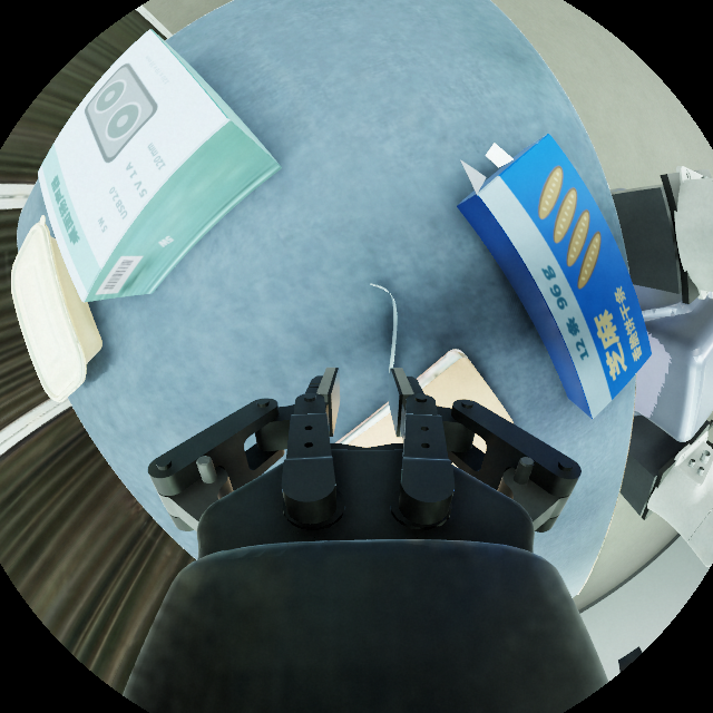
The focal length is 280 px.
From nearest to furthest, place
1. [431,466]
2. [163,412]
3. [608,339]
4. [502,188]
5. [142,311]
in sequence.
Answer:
[431,466] < [502,188] < [608,339] < [142,311] < [163,412]

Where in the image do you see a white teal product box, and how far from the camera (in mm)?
[132, 224], 126 mm

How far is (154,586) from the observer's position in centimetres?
32.0

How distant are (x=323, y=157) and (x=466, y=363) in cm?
19.2

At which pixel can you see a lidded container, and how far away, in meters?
(40, 338), 0.171 meters

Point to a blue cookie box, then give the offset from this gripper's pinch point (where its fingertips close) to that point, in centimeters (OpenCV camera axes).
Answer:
(585,330), offset (16.7, -3.7, 1.1)

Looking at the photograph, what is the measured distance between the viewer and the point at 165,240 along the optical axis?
163 mm

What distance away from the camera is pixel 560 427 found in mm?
243

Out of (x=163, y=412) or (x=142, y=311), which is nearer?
(x=142, y=311)

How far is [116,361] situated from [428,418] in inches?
12.44

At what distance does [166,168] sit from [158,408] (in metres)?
0.231

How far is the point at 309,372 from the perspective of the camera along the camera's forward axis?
228mm

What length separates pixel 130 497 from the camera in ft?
1.400

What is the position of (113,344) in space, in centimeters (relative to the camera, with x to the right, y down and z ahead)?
(-25.9, -1.2, 22.4)

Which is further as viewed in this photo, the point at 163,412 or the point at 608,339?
the point at 163,412

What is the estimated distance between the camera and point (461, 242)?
0.193 metres

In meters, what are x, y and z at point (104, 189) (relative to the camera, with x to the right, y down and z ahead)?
(-0.173, -0.114, 0.115)

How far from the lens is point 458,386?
21.5 centimetres

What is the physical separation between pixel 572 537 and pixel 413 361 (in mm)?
455

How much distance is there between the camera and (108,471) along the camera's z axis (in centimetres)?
44.7
